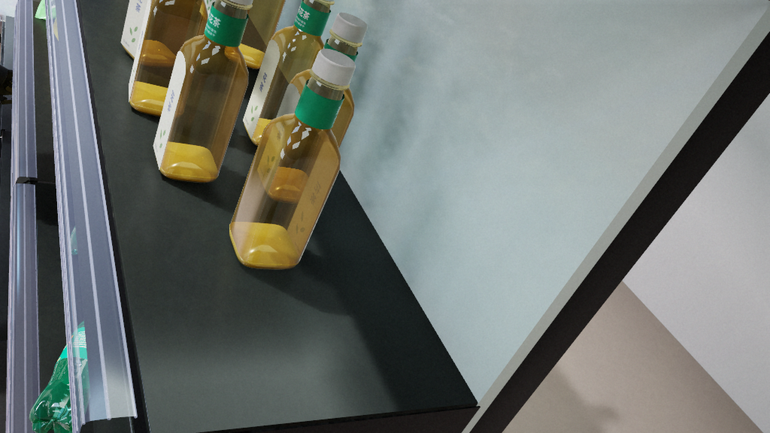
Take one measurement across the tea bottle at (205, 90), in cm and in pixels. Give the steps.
True size ≈ 7.2 cm
Endpoints: (169, 81), (242, 100)
Apparent size = √((242 - 169)² + (100 - 81)²) = 75 px
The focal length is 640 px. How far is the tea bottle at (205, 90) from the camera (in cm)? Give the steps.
Distance from the camera = focal length × true size / apparent size = 640 × 7.2 / 75 = 61.4 cm
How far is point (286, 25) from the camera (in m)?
0.944
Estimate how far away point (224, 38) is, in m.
0.554
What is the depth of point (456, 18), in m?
0.603
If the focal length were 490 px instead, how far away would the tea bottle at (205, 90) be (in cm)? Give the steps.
Distance from the camera = focal length × true size / apparent size = 490 × 7.2 / 75 = 47.0 cm
